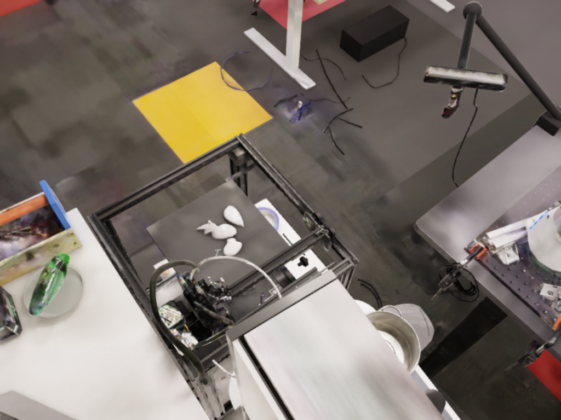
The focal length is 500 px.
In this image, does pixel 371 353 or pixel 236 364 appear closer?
pixel 371 353

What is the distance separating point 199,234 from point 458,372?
5.425ft

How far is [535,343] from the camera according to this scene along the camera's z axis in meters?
1.272

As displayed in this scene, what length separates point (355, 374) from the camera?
0.498m

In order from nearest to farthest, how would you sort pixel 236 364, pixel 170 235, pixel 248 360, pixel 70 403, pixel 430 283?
1. pixel 248 360
2. pixel 236 364
3. pixel 70 403
4. pixel 170 235
5. pixel 430 283

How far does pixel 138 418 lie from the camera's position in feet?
2.821

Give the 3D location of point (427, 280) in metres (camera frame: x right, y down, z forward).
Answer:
(0.726, 0.350, 2.492)

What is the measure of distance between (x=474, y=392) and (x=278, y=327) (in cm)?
201.2

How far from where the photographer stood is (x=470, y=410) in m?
2.171

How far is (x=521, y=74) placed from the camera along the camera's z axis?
4.840 ft

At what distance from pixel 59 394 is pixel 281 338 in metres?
0.561

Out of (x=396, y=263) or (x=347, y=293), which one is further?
(x=396, y=263)

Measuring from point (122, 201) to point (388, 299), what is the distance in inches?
65.28

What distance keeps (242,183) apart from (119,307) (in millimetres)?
491

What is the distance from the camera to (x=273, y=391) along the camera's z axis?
645 millimetres

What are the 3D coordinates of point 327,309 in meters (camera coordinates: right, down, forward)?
(0.049, 0.106, 0.533)

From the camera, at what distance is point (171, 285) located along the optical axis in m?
1.474

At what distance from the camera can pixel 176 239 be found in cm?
109.6

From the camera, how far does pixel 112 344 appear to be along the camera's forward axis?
926 millimetres

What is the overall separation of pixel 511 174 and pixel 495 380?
3.878 ft

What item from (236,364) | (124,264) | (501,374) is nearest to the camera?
(236,364)

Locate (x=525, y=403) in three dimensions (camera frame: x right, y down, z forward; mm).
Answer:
(1063, 841, 2193)

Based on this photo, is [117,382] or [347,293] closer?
[347,293]
